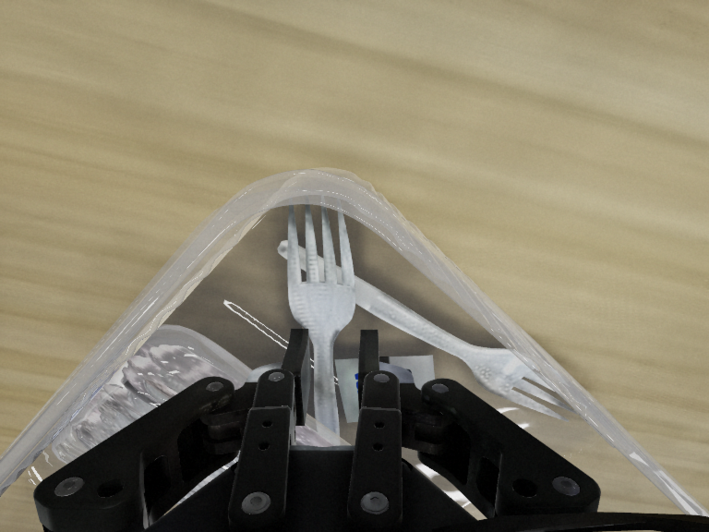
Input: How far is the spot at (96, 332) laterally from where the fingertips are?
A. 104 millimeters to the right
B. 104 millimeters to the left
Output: B
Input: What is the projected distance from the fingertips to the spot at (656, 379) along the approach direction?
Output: 15 millimeters
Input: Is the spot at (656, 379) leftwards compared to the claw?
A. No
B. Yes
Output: A
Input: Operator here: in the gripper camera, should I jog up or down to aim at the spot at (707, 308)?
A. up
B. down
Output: A
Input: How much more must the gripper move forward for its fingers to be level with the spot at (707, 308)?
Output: 7 millimeters
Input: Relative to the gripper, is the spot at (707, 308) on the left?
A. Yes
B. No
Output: B
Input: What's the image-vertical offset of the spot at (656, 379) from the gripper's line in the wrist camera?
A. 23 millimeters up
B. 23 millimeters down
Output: B
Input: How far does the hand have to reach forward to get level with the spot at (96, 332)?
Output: 8 millimeters
